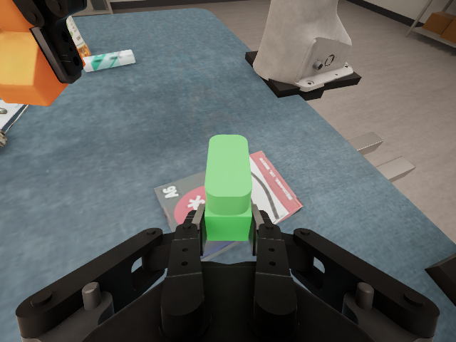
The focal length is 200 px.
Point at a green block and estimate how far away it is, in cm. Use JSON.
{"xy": [230, 160], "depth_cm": 13.5}
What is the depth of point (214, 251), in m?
0.202
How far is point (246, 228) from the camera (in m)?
0.139
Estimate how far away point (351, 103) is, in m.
1.699
